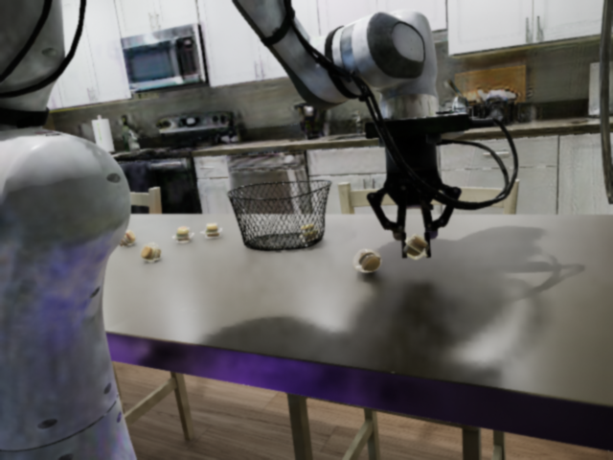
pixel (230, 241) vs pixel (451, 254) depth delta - 0.230 metres
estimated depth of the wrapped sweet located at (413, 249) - 0.702 metres
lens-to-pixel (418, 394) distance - 0.459 metres
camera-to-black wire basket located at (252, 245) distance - 0.925 metres
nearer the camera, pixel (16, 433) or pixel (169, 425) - Pixel (16, 433)
